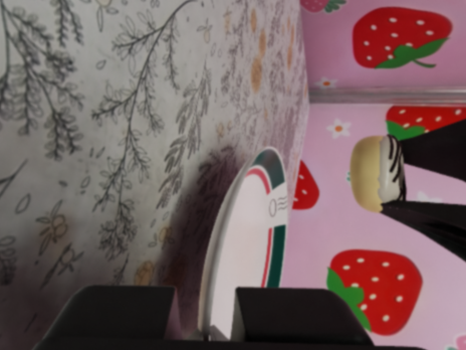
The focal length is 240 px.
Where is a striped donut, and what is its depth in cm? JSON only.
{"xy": [376, 185], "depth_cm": 19.5}
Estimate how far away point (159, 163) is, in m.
0.144
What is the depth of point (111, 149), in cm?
11.3
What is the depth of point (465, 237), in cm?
17.0
